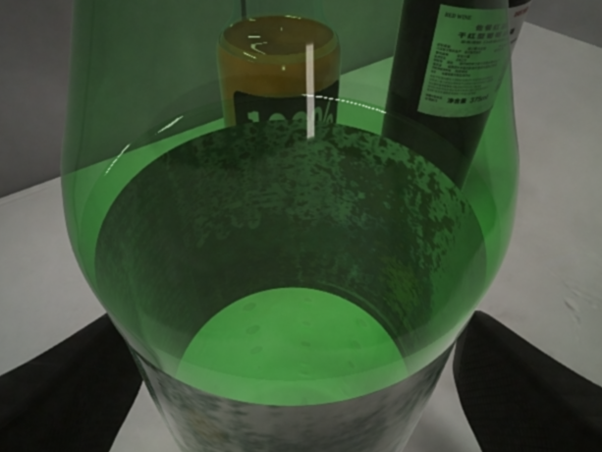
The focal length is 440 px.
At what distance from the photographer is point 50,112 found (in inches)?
11.70

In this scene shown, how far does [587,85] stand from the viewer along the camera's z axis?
439mm

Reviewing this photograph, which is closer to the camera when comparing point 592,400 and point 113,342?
point 592,400

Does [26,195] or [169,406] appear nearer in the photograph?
[169,406]

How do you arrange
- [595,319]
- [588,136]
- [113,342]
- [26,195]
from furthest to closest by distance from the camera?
[588,136] → [26,195] → [595,319] → [113,342]

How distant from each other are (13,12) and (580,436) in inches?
12.63

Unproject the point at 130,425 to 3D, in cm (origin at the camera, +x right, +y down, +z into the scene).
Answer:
(-7.8, 9.1, 19.9)

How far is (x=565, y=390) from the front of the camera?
0.082 meters

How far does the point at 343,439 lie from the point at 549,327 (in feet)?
0.730

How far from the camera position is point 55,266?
0.264 metres

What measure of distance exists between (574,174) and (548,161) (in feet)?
0.070

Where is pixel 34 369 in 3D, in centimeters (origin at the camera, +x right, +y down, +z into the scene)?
(-5.3, 2.8, 8.6)

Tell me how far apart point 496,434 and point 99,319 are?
0.324 ft

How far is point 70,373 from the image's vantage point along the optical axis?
8.7 cm

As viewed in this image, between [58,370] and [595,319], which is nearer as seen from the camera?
[58,370]

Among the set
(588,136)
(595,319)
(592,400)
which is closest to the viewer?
(592,400)

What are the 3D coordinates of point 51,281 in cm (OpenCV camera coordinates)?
(-14.7, 3.3, 25.6)

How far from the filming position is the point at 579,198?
1.036ft

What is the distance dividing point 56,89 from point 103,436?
262 mm

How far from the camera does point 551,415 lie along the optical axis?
0.257 feet

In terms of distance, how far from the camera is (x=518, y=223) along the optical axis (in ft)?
0.974

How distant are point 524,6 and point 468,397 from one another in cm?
18.2

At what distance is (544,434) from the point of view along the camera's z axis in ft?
0.264
